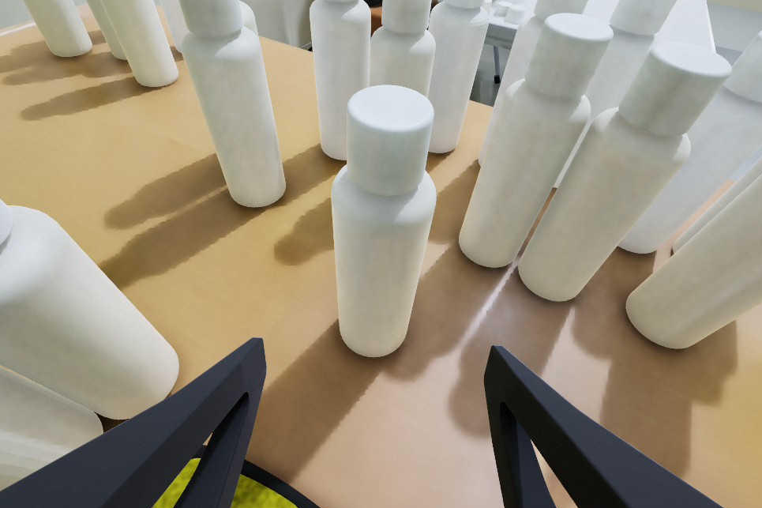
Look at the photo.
how do i move the hand so it points straight at the white bottle near <146, 42>, left/right and up/down
Answer in centimeters. Round it. Count right and up as positive. (-20, 8)
Quick one: lateral offset from the jaws to the point at <676, 236>? Answer in centimeters. Round it. Positive means right. 20
What is the projected distance from the fingertips to the white bottle near <146, 42> along the approach direction? Answer in centimeters. Round it. 28
How far is the point at <232, 149> displaced sideways from the gripper fingers? Answer in centimeters. Round it. Count right as positive. -9
You're looking through the wrist camera. How would you move to aim straight at the white plastic bottle near <373, 236>? Answer in centimeters. Round it. Positive means right and up. (0, 3)
What is the distance between the camera and the white plastic bottle near <373, 236>? Answer in centimeters. Round it. 12
The point at <427, 59>, relative to the gripper: left side or right side? right
What's the end-effector-frame vertical offset between the gripper's line and the point at <427, 59>? Answer in centimeters. Round it. Use signs: + is up. 7
